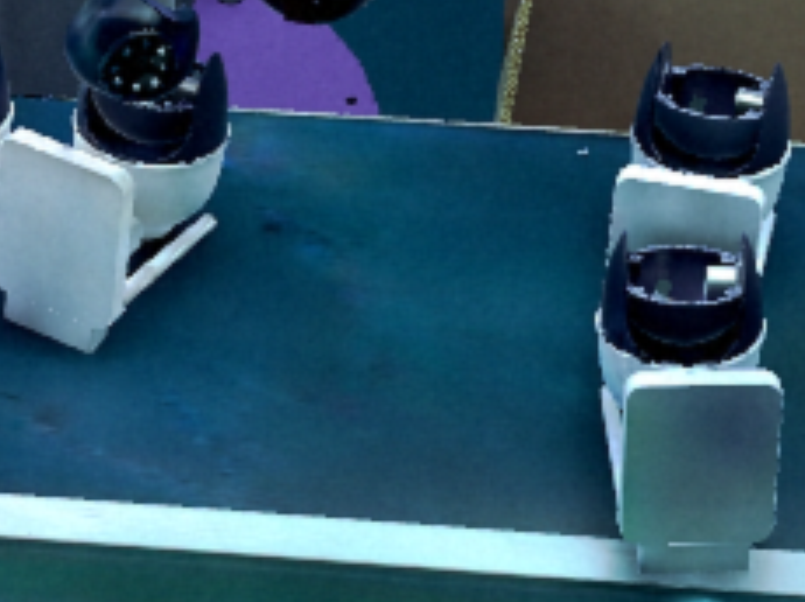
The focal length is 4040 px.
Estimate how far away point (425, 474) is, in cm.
294.9
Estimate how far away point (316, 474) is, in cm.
295.2
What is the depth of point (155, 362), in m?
3.04
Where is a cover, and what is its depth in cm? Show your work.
Location: (138, 36)
Edges: (73, 20), (192, 69)
Span in the image = √((192 - 73)² + (69 - 20)²) = 129 px
Actual span ≈ 9.8 cm
Depth = focal length · actual span / span in the image = 4040 · 9.8 / 129 = 306.9 cm
